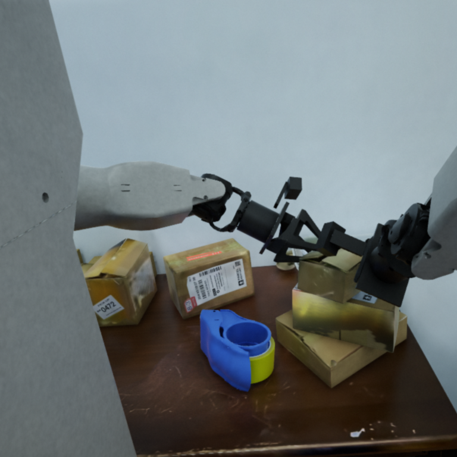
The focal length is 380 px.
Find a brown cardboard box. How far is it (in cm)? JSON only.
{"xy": [208, 280], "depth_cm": 82.6}
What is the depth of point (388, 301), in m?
0.522
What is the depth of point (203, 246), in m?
0.898
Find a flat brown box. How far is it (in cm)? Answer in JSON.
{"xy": [314, 351], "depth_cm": 62.9}
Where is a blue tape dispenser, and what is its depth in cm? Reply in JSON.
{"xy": [252, 354], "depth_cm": 62.2}
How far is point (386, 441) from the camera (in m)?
0.519
